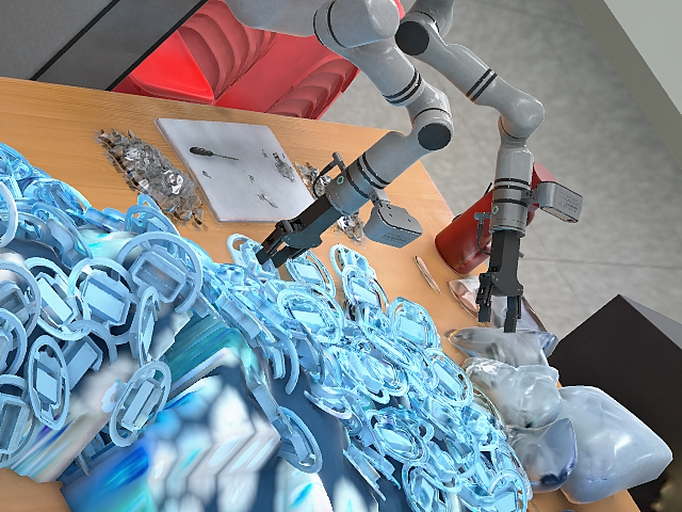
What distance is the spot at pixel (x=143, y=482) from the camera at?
~2.76 m
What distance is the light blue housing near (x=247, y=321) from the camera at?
~2.91 m
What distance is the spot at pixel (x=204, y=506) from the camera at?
~2.86 m
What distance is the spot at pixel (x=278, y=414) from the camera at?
~2.87 m
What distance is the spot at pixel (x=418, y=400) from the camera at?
~3.44 m
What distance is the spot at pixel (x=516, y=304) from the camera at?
~3.76 m
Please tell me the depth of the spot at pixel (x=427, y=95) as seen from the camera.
~3.38 m
